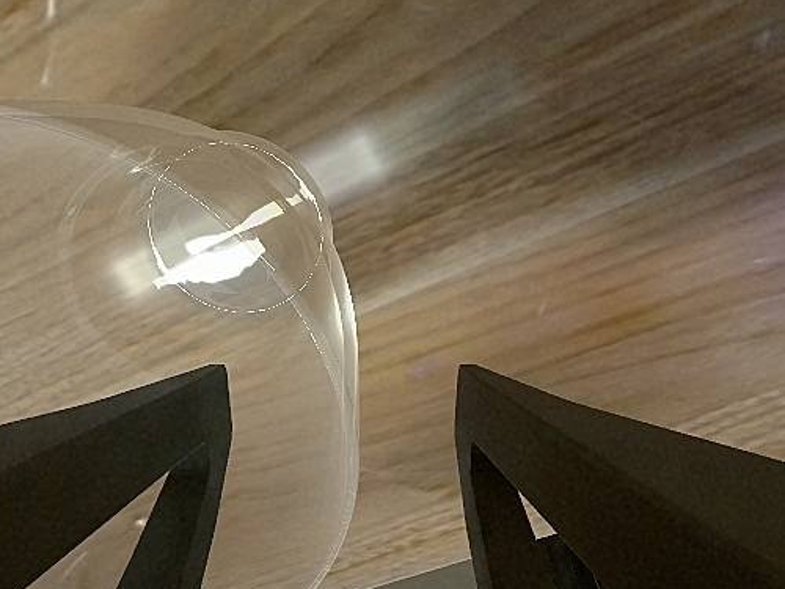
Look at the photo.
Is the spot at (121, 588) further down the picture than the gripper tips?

yes

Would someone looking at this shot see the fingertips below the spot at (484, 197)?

yes

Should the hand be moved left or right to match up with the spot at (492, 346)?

right

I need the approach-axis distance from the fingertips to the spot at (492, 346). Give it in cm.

8

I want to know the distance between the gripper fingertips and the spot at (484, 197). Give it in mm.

91

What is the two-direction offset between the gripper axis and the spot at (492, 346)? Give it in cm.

4 right, 3 down

